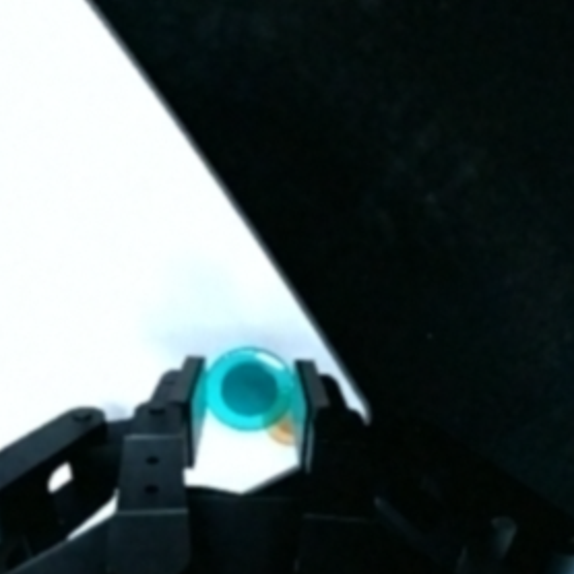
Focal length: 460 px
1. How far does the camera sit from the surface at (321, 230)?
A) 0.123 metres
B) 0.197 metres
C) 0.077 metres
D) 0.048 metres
B)
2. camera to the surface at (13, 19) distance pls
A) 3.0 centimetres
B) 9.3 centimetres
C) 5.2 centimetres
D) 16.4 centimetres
D)
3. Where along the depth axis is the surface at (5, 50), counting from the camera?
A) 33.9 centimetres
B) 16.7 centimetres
B)
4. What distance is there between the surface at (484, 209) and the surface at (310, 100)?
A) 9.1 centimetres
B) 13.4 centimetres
A)
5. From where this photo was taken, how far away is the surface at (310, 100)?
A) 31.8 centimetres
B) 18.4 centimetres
B)
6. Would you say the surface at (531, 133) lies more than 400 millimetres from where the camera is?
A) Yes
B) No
B)
